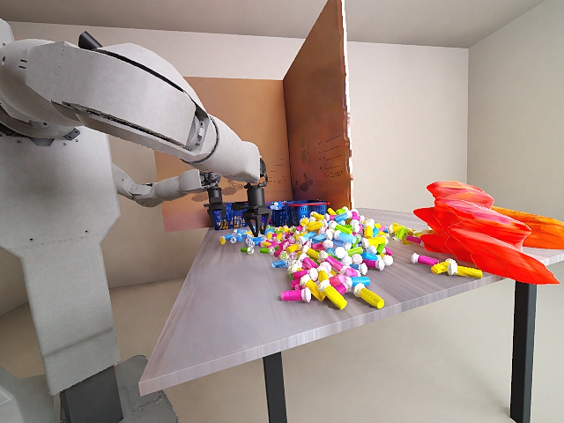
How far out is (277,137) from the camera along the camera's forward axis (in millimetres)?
1477

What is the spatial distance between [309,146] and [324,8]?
1.849ft

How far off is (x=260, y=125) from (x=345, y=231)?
1.137m

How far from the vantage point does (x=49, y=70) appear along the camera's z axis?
226 mm

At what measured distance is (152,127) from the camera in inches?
9.13

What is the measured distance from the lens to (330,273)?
1.564ft

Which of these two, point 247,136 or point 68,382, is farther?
point 247,136

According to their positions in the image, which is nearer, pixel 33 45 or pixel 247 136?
pixel 33 45

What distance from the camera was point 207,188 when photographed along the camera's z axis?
3.050ft

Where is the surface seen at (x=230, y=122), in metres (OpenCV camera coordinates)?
(-0.338, -0.586, 1.399)

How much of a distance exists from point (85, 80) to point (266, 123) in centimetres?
133.1

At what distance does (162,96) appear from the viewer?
23.1cm

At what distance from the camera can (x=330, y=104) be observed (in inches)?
36.28

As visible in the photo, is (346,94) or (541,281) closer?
(541,281)

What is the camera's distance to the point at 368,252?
554 mm

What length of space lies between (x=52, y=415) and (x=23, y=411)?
0.121m

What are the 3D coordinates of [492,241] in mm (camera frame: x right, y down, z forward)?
(452, 64, 460)
